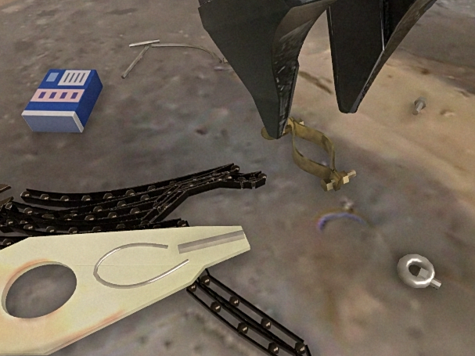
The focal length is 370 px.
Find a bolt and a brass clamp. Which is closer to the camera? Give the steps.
Bolt: pixel (421, 277), depth ≈ 19.8 cm
Brass clamp: pixel (296, 127), depth ≈ 26.7 cm
Comparison: 19.8 < 26.7
Closer: bolt
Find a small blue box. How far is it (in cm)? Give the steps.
Location: (79, 95)
Edge pixels: (37, 88), (90, 112)
Span in pixels = sqrt((90 - 37)^2 + (112 - 88)^2) = 58 px
Actual span ≈ 4.4 cm
Distance = focal length * actual span / span in pixels = 370 * 4.4 / 58 = 28.1 cm
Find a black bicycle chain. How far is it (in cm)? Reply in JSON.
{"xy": [120, 217], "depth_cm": 22.8}
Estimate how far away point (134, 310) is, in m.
0.191
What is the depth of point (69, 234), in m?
0.222
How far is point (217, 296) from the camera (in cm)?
19.8
